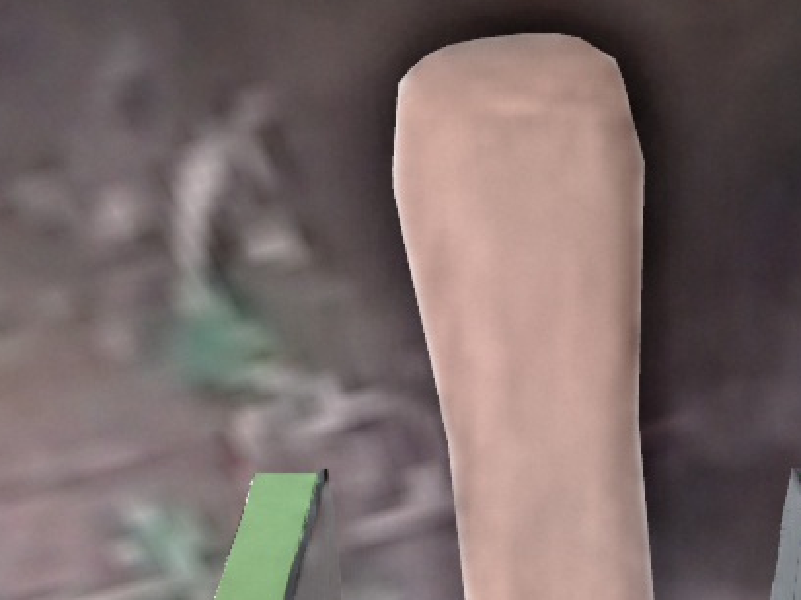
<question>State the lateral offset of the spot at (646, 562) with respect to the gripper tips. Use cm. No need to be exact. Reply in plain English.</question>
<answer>In the left-right direction, the spot at (646, 562) is displaced from the claw by 1 cm right.</answer>
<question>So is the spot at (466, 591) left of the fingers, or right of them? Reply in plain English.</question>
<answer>The lateral correction needed for the spot at (466, 591) is to the left.</answer>
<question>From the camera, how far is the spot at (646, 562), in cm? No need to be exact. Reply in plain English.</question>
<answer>By my estimate, the spot at (646, 562) is 18 cm from the camera.</answer>
